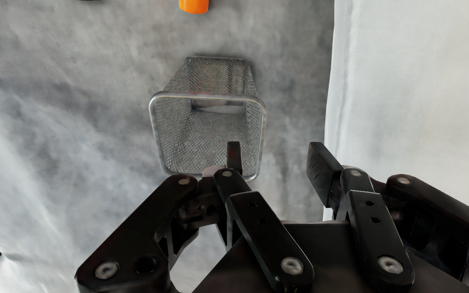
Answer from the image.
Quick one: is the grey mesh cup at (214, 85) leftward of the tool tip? yes
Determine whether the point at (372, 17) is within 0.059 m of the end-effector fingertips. no
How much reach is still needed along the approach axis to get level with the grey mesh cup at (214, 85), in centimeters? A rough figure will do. Still 18 cm.
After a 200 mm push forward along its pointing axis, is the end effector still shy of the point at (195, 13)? no
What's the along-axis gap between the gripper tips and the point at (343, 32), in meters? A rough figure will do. Around 0.04 m forward.
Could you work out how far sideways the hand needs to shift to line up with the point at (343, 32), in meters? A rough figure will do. My estimate is 0.05 m right.
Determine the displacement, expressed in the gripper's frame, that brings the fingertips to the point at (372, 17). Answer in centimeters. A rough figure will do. It's 5 cm right, 8 cm up and 1 cm forward in the gripper's frame.
